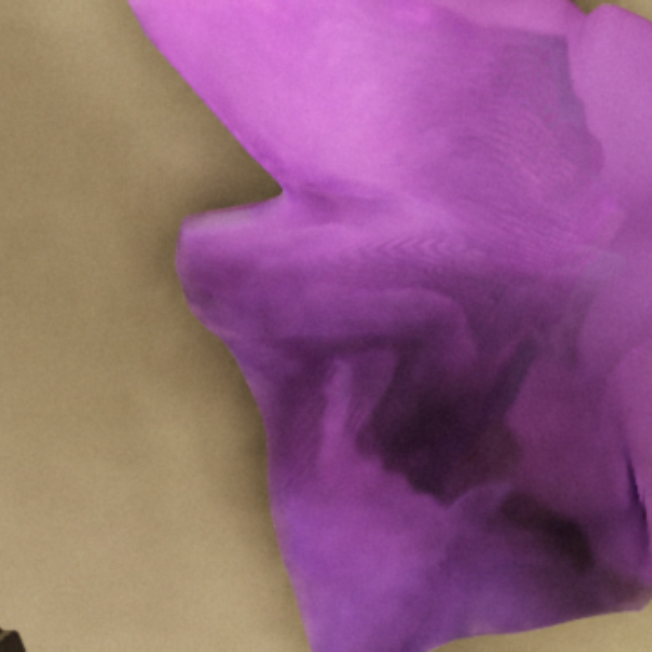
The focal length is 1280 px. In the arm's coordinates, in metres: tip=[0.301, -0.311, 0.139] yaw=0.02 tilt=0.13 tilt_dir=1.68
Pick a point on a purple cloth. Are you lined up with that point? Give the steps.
Purple cloth: pixel (497, 227)
Spot straight below the gripper: (415, 400)
Error right in the picture: about 0.011 m
Error up in the picture: about 0.027 m
Picture right, in the arm's axes = (cos(yaw), sin(yaw)) = (cos(0.02), sin(0.02)) = (1.000, 0.020)
Picture up, in the arm's axes = (-sin(yaw), cos(yaw)) = (-0.020, 1.000)
Move = error right * picture right + error up * picture up = 0.011 * (1.000, 0.020) + 0.027 * (-0.020, 1.000) = (0.010, 0.027) m
Target = tip + move = (0.301, -0.311) + (0.010, 0.027) = (0.311, -0.284) m
Distance to move = sqrt(0.010^2 + 0.027^2) = 0.029 m
Lined up (within 0.02 m)? 0.029 >= 0.02, so no
